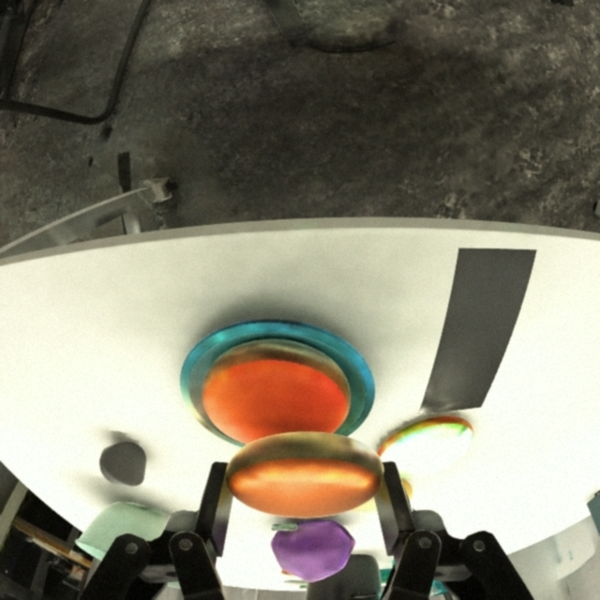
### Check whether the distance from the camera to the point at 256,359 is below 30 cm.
yes

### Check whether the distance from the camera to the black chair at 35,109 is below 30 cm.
no

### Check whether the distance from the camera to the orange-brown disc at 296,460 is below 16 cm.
yes

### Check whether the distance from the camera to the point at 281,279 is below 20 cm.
yes

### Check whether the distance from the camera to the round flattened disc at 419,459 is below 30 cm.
yes

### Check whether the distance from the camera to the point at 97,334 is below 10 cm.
no

